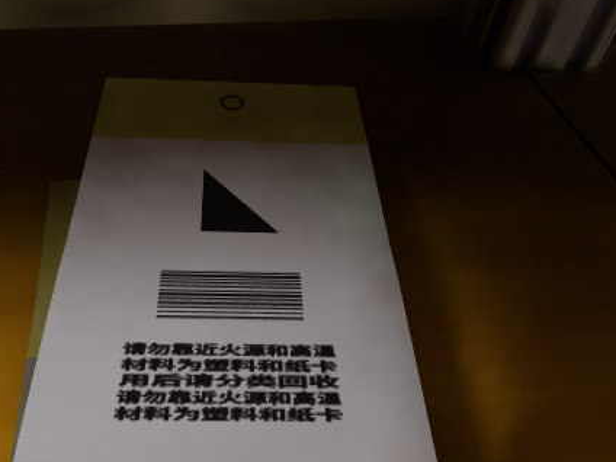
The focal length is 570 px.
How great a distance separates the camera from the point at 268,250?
5.12 inches

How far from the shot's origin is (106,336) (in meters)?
0.111

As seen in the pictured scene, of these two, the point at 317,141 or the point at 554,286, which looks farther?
the point at 554,286

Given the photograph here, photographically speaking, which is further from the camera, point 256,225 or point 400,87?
point 400,87

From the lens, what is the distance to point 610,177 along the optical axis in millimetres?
228

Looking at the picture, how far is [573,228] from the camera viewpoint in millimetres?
207

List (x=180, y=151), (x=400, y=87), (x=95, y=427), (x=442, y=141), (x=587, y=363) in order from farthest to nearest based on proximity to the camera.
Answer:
(x=400, y=87) > (x=442, y=141) > (x=587, y=363) > (x=180, y=151) > (x=95, y=427)

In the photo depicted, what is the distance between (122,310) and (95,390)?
17 mm

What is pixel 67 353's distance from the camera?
0.107 meters

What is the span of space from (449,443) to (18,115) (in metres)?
0.190

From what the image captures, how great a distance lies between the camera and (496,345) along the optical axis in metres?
0.170

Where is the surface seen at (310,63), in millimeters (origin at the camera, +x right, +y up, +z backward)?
(0, 77, -262)

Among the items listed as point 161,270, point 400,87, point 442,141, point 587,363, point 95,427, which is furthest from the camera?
point 400,87

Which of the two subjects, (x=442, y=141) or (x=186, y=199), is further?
(x=442, y=141)

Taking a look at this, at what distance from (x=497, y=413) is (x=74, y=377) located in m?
0.107

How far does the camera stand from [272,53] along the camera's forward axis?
26.4 centimetres

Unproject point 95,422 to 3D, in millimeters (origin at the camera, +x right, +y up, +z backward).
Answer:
(-38, -34, -101)

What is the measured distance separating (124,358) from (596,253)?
0.160 m

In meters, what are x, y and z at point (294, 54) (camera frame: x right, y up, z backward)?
(-0.007, 0.083, -0.265)

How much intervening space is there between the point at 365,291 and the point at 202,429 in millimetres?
45

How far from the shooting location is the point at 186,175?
0.141 m

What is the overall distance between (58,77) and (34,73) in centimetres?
1.1

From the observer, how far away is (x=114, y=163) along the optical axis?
0.140m
